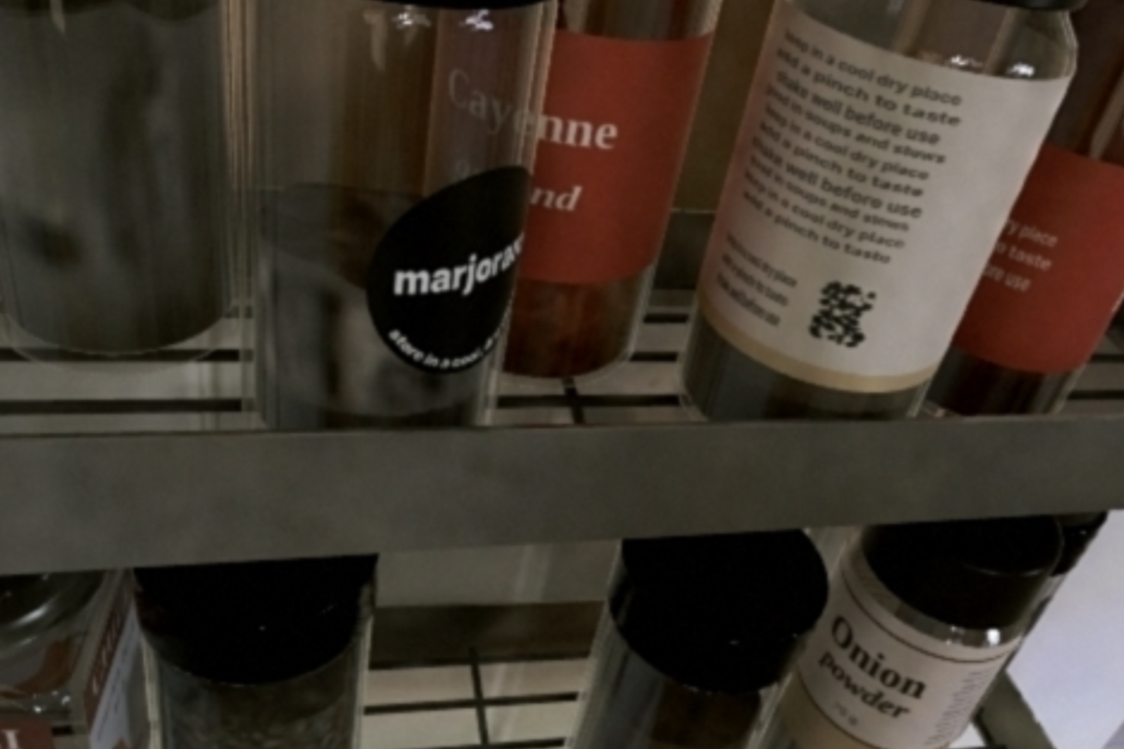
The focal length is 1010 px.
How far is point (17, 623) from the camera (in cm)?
15.6
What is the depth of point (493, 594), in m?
0.289
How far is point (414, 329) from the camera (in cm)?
13.7
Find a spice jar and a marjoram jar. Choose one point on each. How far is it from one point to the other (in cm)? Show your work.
Spice jar: pixel (888, 214), depth ≈ 14.8 cm
Marjoram jar: pixel (362, 178), depth ≈ 12.3 cm
Difference across the image ≈ 7.1 cm
Depth difference = 14.8 − 12.3 = 2.5 cm
Distance = √(difference across the image² + depth difference²) = √(7.1² + 2.5²) = 7.5 cm
